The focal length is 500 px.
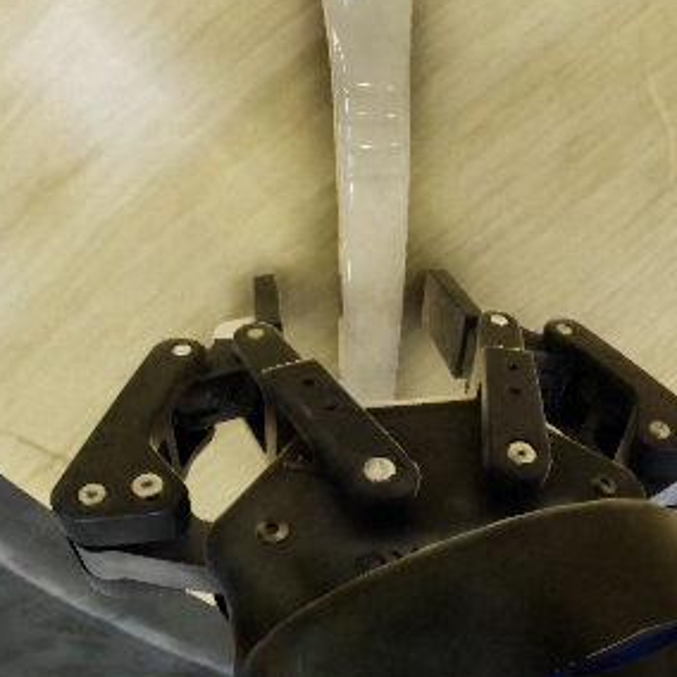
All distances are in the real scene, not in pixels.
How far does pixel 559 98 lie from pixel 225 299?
13.7 centimetres

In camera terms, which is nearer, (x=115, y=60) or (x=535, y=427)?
(x=535, y=427)

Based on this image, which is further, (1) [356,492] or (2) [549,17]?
(2) [549,17]

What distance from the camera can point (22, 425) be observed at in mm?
182

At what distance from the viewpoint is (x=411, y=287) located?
17.8cm

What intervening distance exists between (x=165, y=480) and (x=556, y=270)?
0.537 ft

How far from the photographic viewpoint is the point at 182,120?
5.31 inches

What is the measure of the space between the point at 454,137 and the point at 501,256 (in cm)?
4.8

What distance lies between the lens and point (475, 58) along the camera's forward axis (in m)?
0.14

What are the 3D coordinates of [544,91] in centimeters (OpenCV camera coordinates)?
(7.3, -8.2, 14.8)

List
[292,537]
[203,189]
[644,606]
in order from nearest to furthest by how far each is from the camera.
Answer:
[644,606], [292,537], [203,189]

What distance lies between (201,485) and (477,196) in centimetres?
16.5

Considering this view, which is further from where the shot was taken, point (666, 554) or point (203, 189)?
point (203, 189)

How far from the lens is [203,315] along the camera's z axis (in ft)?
0.56

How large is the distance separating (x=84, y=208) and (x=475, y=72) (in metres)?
0.13

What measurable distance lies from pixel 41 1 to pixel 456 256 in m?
0.16

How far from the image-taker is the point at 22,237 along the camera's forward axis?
142 millimetres

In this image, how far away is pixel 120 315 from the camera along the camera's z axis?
16.4 cm

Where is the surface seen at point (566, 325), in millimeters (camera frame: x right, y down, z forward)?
(64, -3, 132)

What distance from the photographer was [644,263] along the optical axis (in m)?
0.19

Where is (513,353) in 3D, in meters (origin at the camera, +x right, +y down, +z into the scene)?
(0.040, 0.004, 0.110)

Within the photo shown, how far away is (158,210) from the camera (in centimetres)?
14.8

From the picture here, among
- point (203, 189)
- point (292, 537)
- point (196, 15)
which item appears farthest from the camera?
point (203, 189)
